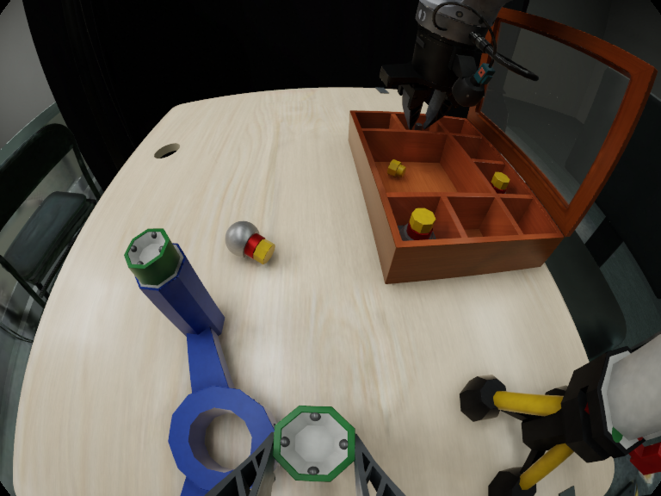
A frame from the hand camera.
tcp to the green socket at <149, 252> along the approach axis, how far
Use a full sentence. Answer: Along the gripper's pointing direction, the green socket at <149, 252> lies ahead of the fingertips by 6.7 cm.
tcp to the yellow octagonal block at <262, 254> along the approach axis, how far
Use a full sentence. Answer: Along the gripper's pointing direction, the yellow octagonal block at <262, 254> lies ahead of the fingertips by 16.1 cm.
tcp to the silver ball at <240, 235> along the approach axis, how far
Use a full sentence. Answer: Along the gripper's pointing direction, the silver ball at <240, 235> lies ahead of the fingertips by 16.1 cm.
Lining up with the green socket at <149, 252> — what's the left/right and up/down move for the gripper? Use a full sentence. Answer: Pointing the fingers straight at the green socket at <149, 252> calls for a shift of 10.1 cm to the left and 6.1 cm up.
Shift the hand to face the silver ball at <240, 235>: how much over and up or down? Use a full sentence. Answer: The lateral and vertical move bringing the gripper in line with the silver ball at <240, 235> is 7.3 cm to the left and 4.7 cm up.
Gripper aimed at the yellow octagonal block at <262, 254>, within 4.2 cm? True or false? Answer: false
